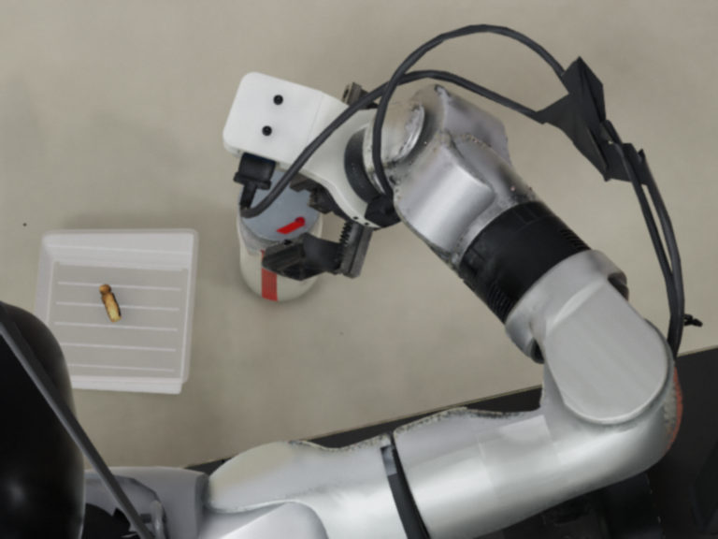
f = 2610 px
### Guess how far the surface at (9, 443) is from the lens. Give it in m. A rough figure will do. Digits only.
1.1

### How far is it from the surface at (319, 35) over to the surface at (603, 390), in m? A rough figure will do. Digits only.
0.5

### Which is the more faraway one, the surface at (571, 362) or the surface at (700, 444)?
surface at (700, 444)

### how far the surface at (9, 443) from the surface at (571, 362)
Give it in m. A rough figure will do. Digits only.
0.3

